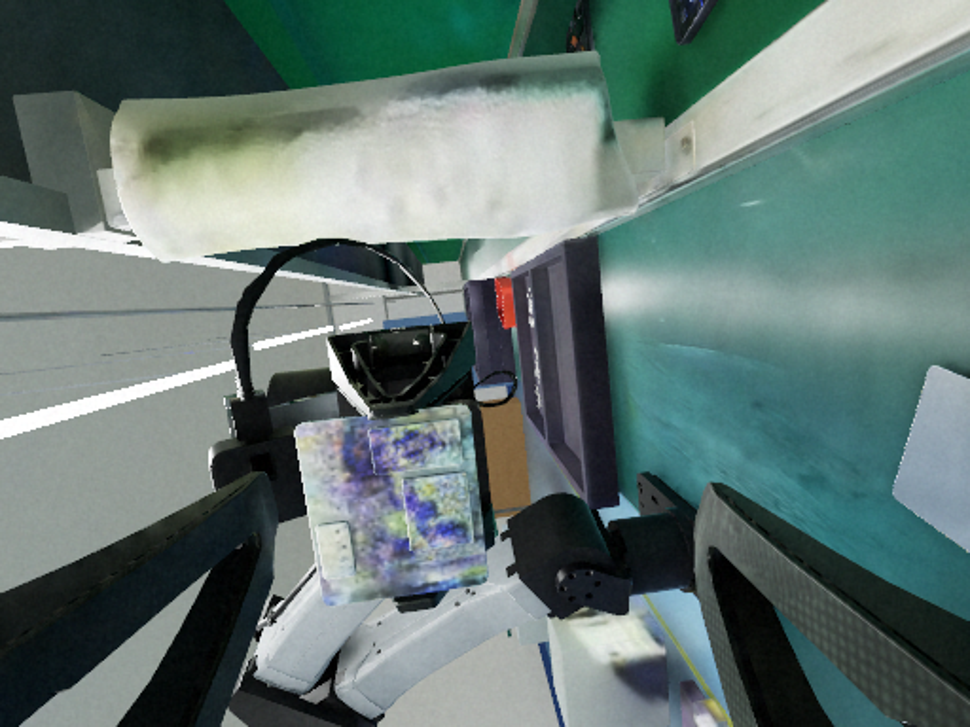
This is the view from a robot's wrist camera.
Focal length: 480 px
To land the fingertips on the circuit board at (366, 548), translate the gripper 1.6 inches left, 2.4 inches down and 1.6 inches forward.
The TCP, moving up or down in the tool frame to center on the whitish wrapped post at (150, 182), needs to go 0.9 inches up.
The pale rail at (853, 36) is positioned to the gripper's right.
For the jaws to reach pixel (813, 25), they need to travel 6.0 inches right, 4.1 inches up and 8.2 inches forward.
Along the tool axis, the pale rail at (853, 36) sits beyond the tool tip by 7.1 inches.
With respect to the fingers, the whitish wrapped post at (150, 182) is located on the left.
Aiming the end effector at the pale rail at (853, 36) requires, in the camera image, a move up.
